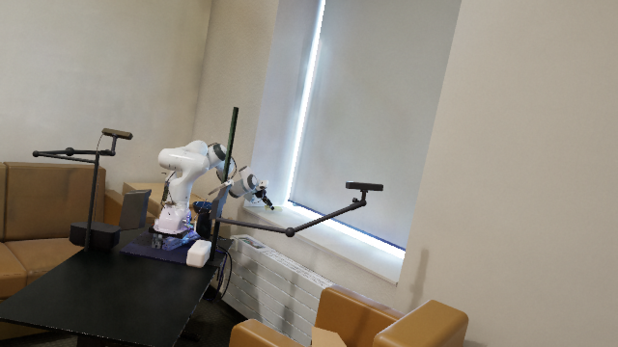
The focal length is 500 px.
Checking: how far is the dark box at pixel column 111, row 237 from my camera right now? Roughly is fine.
=> 2.2 m
Guess how far pixel column 83, row 165 is from the lens. Roughly is fine.
=> 3.3 m
Depth reading at pixel column 354, row 331? Roughly is fine.
=> 2.4 m
Tell me how far it is between the white rounded block at pixel column 196, row 255 and the dark box at pixel column 111, row 237. Roughly is fine.
=> 0.4 m
